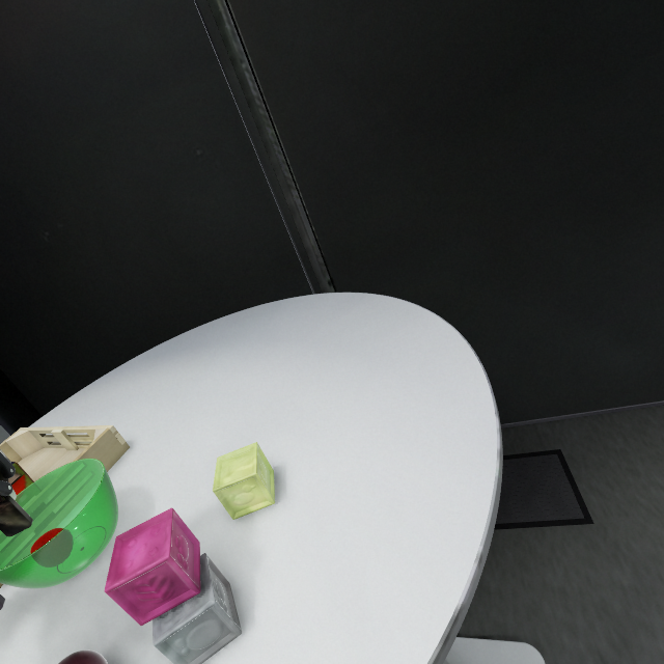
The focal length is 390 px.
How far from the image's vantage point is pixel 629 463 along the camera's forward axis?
1121mm

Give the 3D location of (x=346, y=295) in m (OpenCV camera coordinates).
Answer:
(0.033, -0.087, 0.935)

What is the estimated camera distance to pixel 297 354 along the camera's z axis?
764 mm

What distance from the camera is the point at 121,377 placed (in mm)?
970

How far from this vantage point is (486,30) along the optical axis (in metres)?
0.83

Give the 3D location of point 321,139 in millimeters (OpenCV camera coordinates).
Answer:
(-27, -480, 984)

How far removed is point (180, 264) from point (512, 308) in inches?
39.46

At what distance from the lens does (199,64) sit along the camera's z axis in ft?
3.02

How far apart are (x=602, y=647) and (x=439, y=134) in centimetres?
117.2

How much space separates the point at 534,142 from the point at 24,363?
1.92m

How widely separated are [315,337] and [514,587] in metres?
0.79

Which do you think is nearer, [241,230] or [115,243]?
[241,230]

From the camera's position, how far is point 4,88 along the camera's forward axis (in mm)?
1031

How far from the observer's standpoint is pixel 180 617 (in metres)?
0.33

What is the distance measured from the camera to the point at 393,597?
334 millimetres

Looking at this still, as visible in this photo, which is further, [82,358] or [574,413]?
[82,358]

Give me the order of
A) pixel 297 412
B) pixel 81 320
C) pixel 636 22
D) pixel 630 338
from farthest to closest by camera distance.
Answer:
1. pixel 81 320
2. pixel 630 338
3. pixel 636 22
4. pixel 297 412
